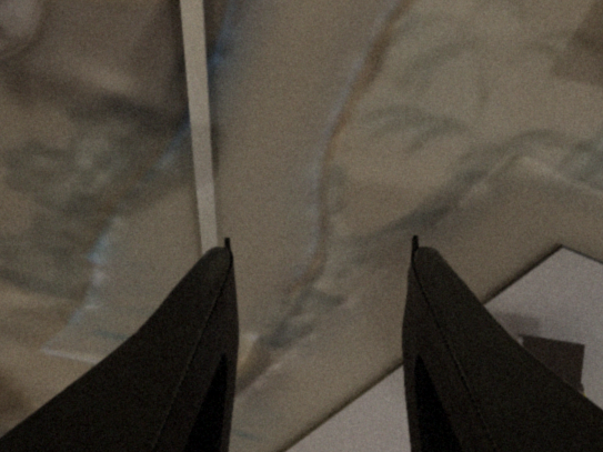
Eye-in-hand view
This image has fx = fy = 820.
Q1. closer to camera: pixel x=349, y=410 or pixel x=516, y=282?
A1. pixel x=516, y=282

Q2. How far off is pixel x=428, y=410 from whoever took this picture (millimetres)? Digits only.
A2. 123

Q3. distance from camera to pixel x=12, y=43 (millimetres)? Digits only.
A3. 153

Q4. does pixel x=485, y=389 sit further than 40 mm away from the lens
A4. Yes

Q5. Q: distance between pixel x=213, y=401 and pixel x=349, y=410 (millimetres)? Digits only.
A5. 156

